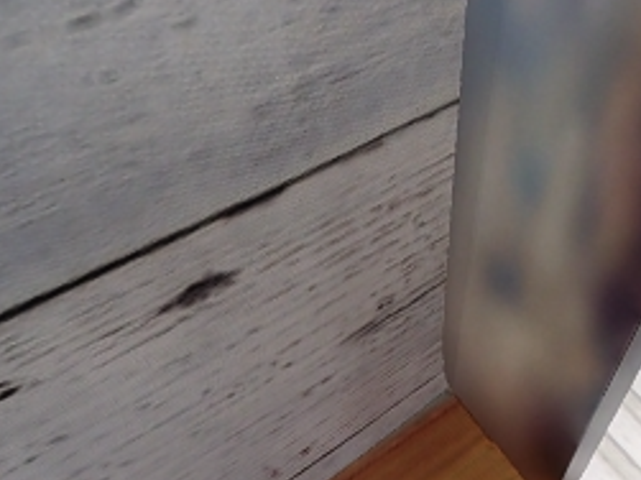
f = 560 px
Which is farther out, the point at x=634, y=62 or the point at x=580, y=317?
the point at x=580, y=317
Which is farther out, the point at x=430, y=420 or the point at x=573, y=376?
the point at x=430, y=420
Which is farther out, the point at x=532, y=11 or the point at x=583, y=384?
the point at x=583, y=384
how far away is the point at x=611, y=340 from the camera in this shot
about 9.5 cm
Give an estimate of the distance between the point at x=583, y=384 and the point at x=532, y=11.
about 7.4 cm
